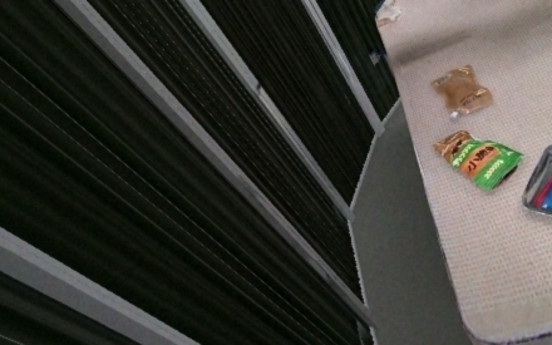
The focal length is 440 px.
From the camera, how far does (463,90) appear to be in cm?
107.4

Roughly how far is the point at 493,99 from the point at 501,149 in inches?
7.44

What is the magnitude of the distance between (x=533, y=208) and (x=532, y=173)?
0.09m

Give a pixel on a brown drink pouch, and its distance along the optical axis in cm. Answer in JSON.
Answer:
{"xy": [457, 99], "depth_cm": 107.5}

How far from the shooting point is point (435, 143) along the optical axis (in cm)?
102.6

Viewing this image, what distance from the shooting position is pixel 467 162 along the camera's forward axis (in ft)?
3.03

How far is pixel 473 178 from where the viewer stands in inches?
35.28

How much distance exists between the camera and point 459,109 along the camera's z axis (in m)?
1.05

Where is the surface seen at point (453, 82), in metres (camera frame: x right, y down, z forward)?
(0.495, -0.241, 1.116)

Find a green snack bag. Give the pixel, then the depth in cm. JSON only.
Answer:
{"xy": [468, 156], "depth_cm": 92.8}

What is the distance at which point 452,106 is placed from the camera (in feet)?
3.53

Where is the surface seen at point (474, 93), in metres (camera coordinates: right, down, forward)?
(0.523, -0.201, 1.050)

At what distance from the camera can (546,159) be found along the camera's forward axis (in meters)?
0.82

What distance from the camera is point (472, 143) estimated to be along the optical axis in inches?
37.18
